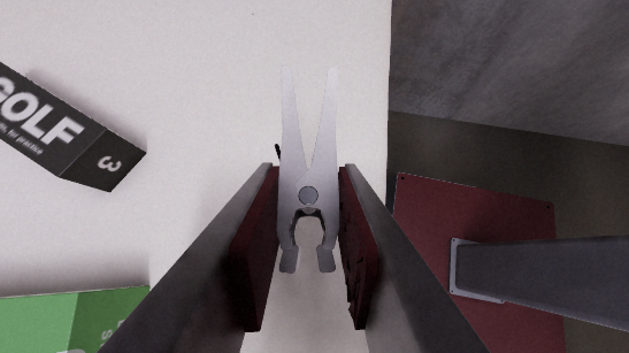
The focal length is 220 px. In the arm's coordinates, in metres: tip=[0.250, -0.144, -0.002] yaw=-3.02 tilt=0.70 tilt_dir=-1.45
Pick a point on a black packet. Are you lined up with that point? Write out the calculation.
Black packet: pixel (74, 153)
Going straight down, the gripper lands at: (309, 197)
Gap right in the picture ≈ -0.152 m
Gap up in the picture ≈ 0.045 m
Picture right, in the arm's axes = (cos(yaw), sin(yaw)) = (cos(-3.02), sin(-3.02)) = (-0.993, -0.121)
Picture up, in the arm's axes = (-sin(yaw), cos(yaw)) = (0.121, -0.993)
Move = gap right × picture right + gap up × picture up = -0.152 × (-0.993, -0.121) + 0.045 × (0.121, -0.993) = (0.156, -0.026) m
Target = tip + move = (0.250, -0.144) + (0.156, -0.026) = (0.406, -0.170) m
Distance to move = √(0.156² + (-0.026)²) = 0.158 m
Lined up (within 0.02 m)? 0.158 ≥ 0.02, so no
